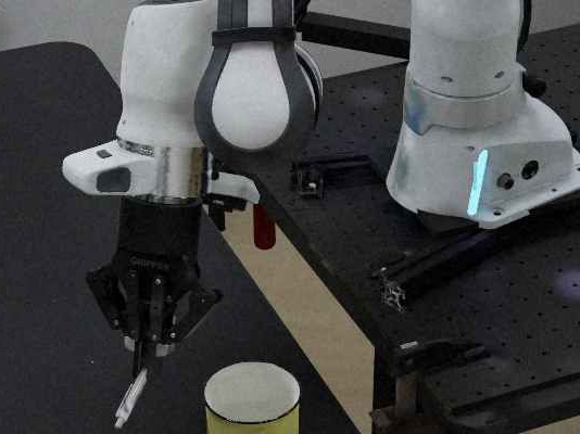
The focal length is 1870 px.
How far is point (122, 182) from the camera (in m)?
1.648
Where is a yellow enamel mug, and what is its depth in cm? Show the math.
Location: (257, 396)
Opposite edges: (206, 425), (298, 425)
Size in pixels = 298 − 206 = 92 px
True size ≈ 8.8 cm
Distance from the camera = focal length × true size ÷ size in pixels = 1870 × 8.8 ÷ 92 = 178.9 cm
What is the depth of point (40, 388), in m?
1.915
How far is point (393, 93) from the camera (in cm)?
228.9
